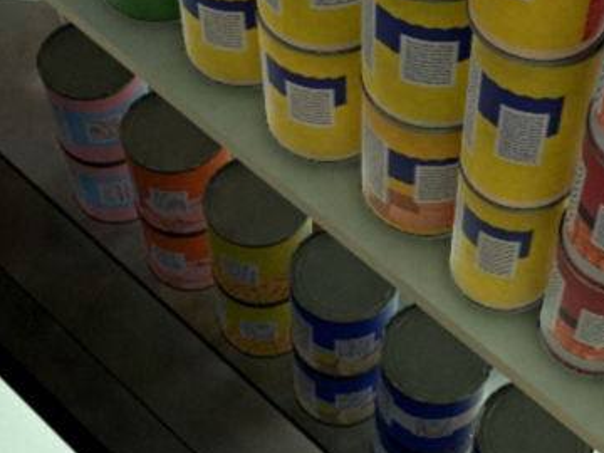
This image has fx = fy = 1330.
<question>What's the camera's distance to the spot at 321,252?</question>
<answer>82.2 centimetres</answer>
<question>Tell me how far into the scene the spot at 119,41 sits, measured from the camera.</question>
<answer>73.2 centimetres</answer>
<question>How much distance separates the camera from the spot at 487,239?</question>
<answer>58.3 centimetres</answer>
<question>What's the camera's distance to the spot at 552,329?</question>
<answer>60.2 centimetres</answer>
